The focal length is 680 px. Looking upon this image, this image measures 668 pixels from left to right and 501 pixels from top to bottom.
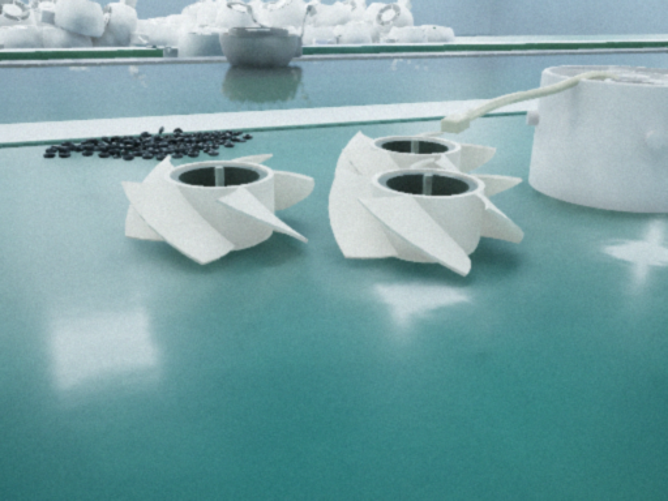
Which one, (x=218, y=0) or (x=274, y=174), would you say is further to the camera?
(x=218, y=0)

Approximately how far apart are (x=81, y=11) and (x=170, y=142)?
29.72 inches

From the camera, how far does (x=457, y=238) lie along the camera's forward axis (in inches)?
5.70

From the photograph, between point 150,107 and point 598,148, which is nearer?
point 598,148

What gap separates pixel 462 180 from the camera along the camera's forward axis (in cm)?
15.6

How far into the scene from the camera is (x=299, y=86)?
452mm

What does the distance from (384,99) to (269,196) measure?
0.27 metres

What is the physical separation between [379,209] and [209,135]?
14.2 centimetres

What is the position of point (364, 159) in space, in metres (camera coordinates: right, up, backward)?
(0.008, 0.024, -0.177)

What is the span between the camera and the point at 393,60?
632 mm

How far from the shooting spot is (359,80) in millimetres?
490

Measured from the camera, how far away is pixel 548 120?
19.3 cm

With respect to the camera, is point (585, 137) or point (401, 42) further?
point (401, 42)

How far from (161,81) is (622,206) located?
35.7cm

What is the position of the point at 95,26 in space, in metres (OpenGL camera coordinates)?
(-0.319, 0.300, -0.912)

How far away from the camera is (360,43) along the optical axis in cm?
105.5

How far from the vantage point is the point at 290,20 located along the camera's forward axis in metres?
1.05

